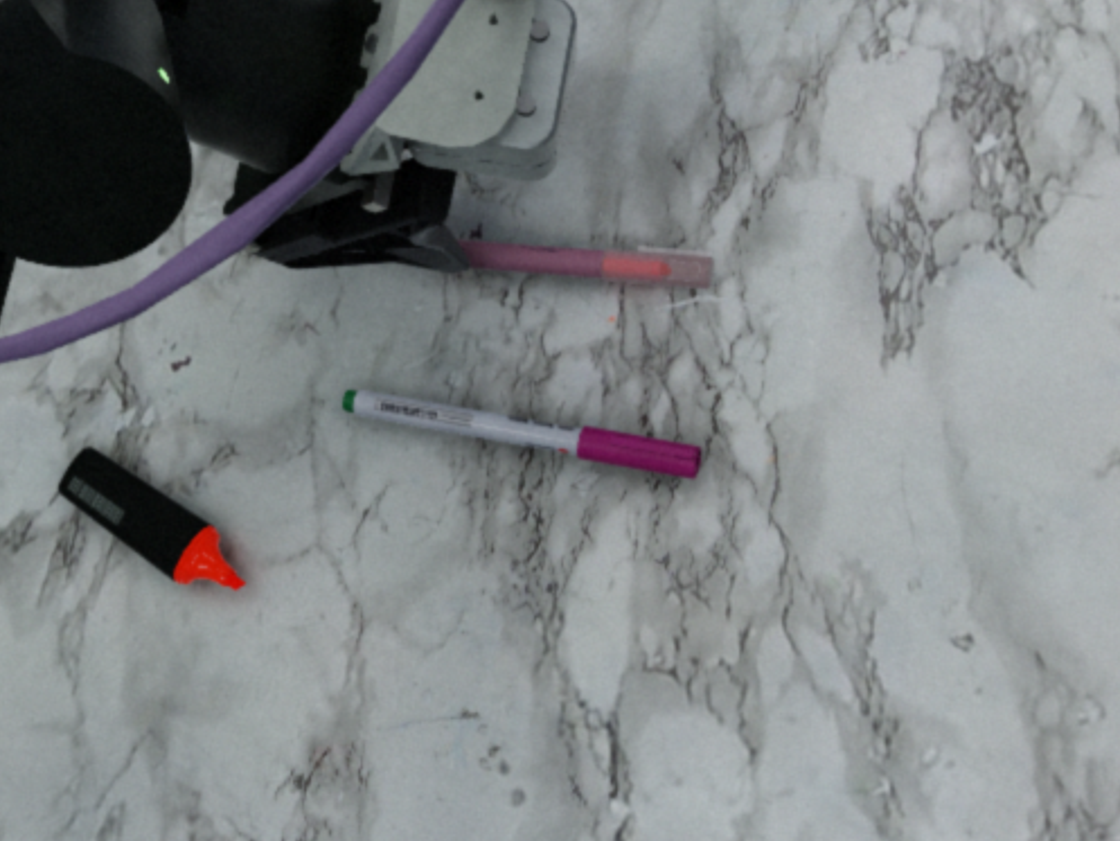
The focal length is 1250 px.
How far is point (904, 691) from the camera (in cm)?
43.2
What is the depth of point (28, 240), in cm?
30.1
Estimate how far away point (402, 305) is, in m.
0.509
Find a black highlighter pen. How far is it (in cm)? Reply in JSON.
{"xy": [152, 524], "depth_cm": 50.2}
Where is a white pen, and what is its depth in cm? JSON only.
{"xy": [377, 404], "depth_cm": 49.1}
